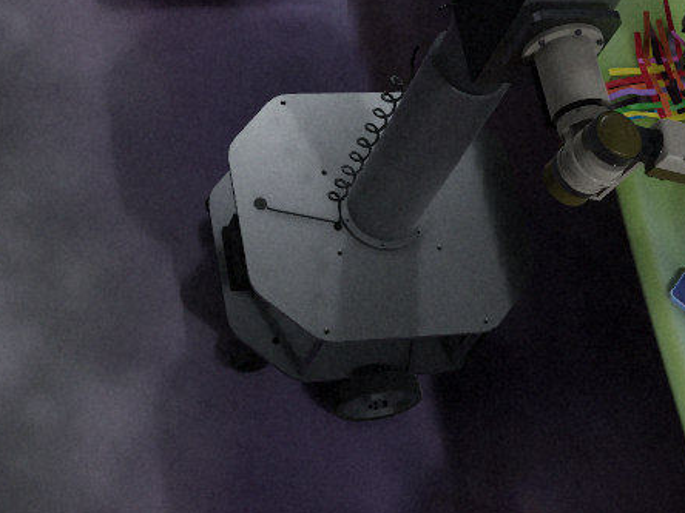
The offset in depth of pixel x=101, y=79 relative to pixel x=529, y=30 is 1.28 m.
For pixel x=36, y=512 versus pixel x=517, y=91, the deeper object is pixel x=517, y=91.
Looking through the camera, pixel x=324, y=290 is about 3.28 m away.
Measured from the camera, pixel x=134, y=144 is 3.73 m away.
The z-distance from the camera to pixel x=330, y=170 is 3.41 m.
A straight line from pixel x=134, y=144 to pixel x=517, y=91 would be 1.00 m long.
